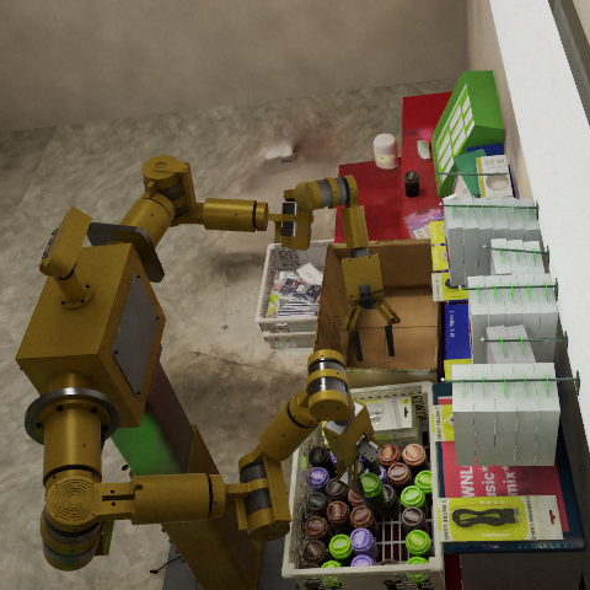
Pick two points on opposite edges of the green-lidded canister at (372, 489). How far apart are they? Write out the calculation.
Actual size ≈ 7.9 cm
Edges: (372, 473), (374, 510)
Size in the image = √((374 − 372)² + (510 − 473)²) = 37 px
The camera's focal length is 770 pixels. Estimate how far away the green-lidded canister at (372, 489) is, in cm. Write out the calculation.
Distance from the camera = focal length × actual size ÷ size in the image = 770 × 7.9 ÷ 37 = 164.4 cm
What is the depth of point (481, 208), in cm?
157.2
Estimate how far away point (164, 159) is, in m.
1.893
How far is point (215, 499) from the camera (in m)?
1.326
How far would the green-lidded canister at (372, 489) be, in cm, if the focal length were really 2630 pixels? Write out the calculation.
Distance from the camera = focal length × actual size ÷ size in the image = 2630 × 7.9 ÷ 37 = 561.5 cm
